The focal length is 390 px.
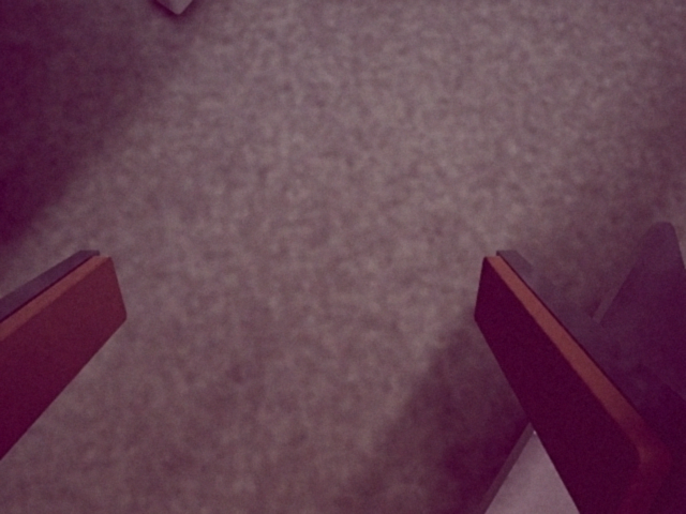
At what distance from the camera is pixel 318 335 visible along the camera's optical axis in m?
0.382

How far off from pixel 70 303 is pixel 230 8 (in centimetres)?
45.3

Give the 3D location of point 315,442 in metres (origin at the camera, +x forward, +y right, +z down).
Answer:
(0.370, -0.026, 0.175)

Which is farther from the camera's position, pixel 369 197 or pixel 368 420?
pixel 369 197

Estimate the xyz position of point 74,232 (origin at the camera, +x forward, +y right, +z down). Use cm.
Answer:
(38.5, -26.3, -2.4)

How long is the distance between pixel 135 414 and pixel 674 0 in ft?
2.360

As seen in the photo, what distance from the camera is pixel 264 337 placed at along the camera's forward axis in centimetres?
38.0

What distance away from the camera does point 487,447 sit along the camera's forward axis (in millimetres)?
376

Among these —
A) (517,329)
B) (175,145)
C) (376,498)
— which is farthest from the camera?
(175,145)

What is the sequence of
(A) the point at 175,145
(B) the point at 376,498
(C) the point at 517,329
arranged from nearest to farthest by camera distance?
(C) the point at 517,329, (B) the point at 376,498, (A) the point at 175,145

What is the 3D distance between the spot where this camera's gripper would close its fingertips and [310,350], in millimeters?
311

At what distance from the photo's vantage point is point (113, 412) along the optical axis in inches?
14.42

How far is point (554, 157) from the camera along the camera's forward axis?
414 mm

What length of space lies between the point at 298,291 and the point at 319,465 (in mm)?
163

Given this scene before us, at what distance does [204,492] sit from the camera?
1.184 ft

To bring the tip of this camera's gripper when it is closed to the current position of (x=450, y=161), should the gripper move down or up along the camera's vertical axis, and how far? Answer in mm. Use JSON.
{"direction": "up", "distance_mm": 106}

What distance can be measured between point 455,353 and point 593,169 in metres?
0.244

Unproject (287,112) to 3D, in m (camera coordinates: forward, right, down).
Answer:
(0.409, -0.057, -0.150)

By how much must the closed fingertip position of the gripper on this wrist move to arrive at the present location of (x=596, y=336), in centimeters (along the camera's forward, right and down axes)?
(-2.9, 4.3, 0.4)

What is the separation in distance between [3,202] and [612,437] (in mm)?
504

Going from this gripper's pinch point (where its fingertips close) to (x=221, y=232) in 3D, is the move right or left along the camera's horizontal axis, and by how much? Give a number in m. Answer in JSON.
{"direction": "left", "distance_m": 0.112}

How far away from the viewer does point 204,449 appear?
0.365m

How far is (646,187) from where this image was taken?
16.31 inches

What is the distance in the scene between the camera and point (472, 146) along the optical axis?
412 mm

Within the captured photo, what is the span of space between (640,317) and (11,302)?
33.1 centimetres

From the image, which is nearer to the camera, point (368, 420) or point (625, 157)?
point (368, 420)

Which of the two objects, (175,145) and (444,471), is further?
(175,145)
